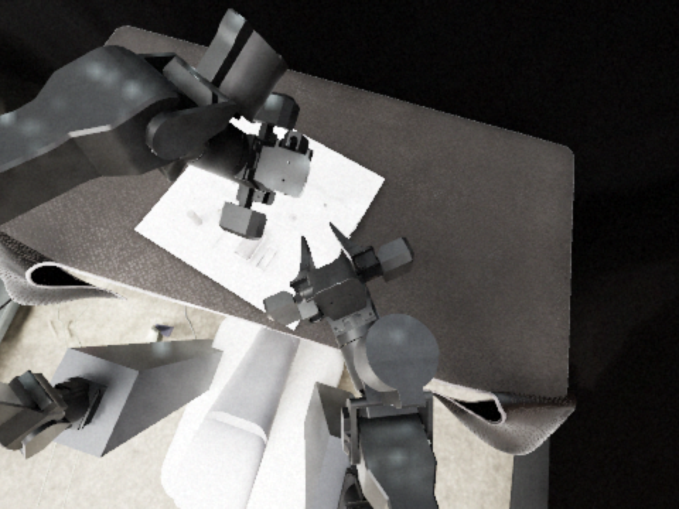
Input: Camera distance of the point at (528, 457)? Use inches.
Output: 49.2
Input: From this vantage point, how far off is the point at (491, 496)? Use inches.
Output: 47.4
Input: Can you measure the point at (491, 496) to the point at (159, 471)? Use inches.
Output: 53.9
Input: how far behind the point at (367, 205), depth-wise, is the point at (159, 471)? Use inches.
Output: 17.2
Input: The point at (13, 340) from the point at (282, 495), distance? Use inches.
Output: 52.8
